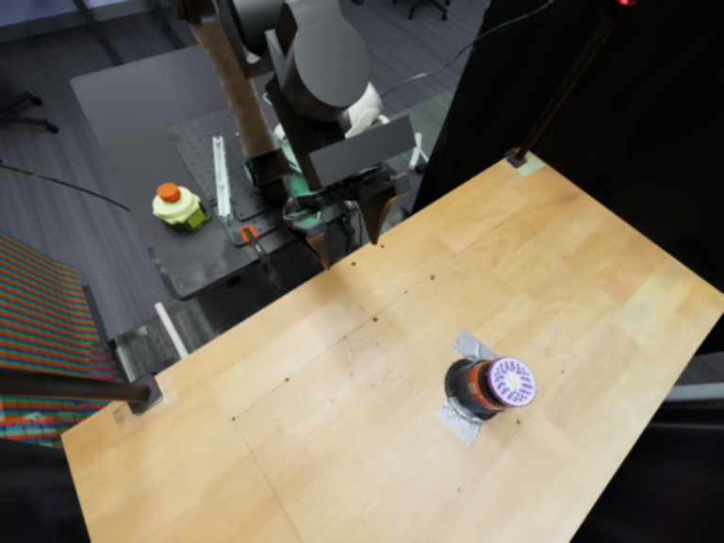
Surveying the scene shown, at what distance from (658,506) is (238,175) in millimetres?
1263

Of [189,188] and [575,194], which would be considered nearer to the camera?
[189,188]

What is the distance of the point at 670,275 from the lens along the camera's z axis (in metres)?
0.654

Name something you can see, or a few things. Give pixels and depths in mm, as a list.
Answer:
- clamp (250, 232): 617 mm
- jar (483, 398): 419 mm
- container (177, 205): 596 mm
- dark grey holder (459, 385): 481 mm

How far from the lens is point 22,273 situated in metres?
1.024

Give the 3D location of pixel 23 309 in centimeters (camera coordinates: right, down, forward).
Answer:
(-112.6, 12.7, 93.6)

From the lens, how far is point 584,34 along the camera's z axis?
61.1 centimetres

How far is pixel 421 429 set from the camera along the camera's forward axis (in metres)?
0.480

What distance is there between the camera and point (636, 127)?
0.634 meters

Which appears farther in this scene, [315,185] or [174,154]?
[174,154]

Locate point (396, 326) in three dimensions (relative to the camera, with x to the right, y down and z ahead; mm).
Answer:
(68, 109, 559)

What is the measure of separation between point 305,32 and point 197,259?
552 millimetres

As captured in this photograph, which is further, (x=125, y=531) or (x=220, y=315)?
(x=220, y=315)

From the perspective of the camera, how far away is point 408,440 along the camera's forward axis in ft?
1.546

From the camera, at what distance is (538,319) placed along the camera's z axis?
0.585 m

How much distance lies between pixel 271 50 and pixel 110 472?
608 mm

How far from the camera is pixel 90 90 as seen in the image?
33.33 inches

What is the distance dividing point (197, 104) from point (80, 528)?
996 mm
